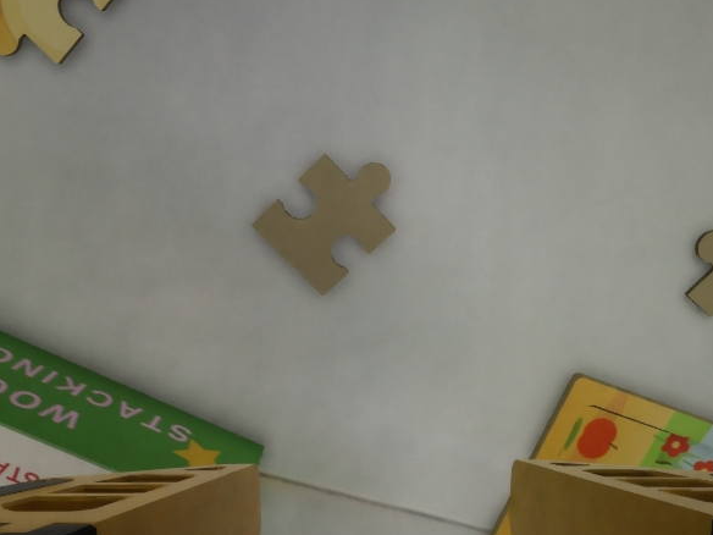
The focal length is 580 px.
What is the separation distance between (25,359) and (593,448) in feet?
0.826

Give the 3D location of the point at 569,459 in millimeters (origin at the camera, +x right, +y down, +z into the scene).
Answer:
(97, 88, 263)

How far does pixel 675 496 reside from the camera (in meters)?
0.060

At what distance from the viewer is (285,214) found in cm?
24.0

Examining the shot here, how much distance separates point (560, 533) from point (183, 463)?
0.613 feet

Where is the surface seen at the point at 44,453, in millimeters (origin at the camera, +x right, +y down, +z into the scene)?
(-114, 68, 215)

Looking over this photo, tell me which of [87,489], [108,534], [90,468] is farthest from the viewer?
[90,468]

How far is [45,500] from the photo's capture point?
0.215ft

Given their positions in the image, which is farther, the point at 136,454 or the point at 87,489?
the point at 136,454

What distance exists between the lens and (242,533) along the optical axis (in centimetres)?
9.7

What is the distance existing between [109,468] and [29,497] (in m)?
0.168

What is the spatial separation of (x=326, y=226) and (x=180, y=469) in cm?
15.4

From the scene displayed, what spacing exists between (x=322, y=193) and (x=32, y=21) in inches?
4.95

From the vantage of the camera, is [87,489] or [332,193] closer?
[87,489]

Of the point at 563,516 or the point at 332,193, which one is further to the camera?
the point at 332,193

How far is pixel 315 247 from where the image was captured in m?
0.243

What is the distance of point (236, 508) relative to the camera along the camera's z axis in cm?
9.3

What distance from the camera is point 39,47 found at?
226 millimetres

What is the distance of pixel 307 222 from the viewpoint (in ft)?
0.789

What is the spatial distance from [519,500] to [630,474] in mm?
23

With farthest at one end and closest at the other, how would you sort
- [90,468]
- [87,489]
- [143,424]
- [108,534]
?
[143,424] → [90,468] → [87,489] → [108,534]

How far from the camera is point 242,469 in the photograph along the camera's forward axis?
0.097 meters

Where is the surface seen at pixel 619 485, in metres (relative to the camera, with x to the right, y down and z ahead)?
(0.031, 0.026, 0.069)
